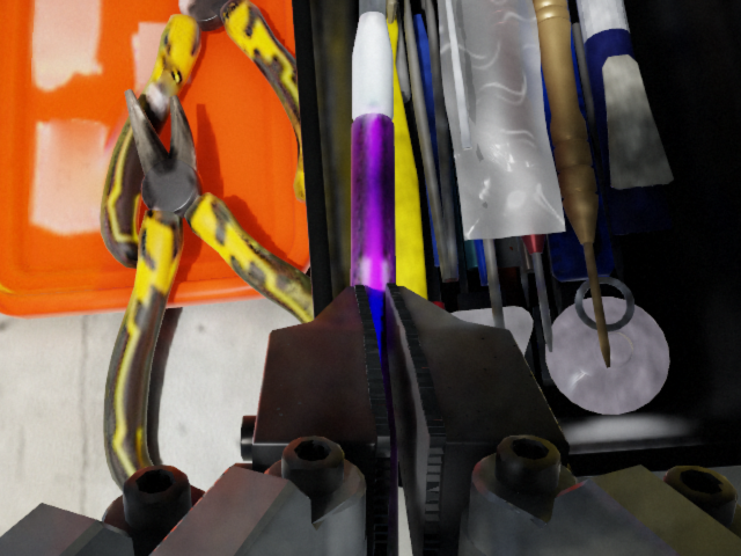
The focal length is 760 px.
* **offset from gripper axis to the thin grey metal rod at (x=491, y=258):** Right 3.8 centimetres / down 2.0 centimetres
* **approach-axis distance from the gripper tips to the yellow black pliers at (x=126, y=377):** 7.6 centimetres
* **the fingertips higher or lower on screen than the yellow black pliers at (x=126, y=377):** Higher
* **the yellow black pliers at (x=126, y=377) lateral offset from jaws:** Left 6.8 centimetres
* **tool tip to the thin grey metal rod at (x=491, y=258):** 8.9 centimetres
